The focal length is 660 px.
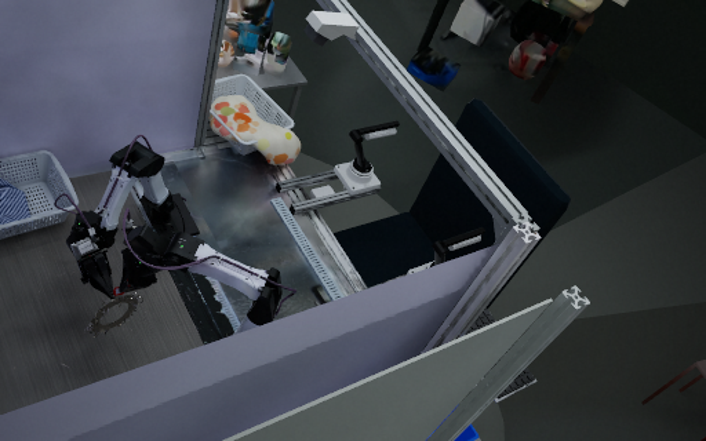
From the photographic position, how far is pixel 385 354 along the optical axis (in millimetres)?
1426

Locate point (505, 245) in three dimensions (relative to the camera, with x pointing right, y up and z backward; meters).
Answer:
(0.280, -0.047, -1.211)

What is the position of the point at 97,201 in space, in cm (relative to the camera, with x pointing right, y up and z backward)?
(-85.0, 6.2, -218.8)

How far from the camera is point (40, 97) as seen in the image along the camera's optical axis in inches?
77.84

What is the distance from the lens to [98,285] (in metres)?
1.76

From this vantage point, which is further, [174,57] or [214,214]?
[214,214]

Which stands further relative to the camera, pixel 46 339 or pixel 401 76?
pixel 46 339

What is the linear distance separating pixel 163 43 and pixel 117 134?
0.38 m

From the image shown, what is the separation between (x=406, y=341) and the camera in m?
1.43

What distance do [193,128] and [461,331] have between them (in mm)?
1433

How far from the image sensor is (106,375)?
1818mm

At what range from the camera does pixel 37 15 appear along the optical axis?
5.835ft

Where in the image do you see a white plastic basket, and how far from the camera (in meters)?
(44, 161), 2.137 meters

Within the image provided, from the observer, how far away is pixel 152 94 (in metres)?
2.20

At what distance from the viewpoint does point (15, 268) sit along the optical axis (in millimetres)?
1948

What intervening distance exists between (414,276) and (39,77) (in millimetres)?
1382

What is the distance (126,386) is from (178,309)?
1130mm

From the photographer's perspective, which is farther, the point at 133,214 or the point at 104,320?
the point at 133,214
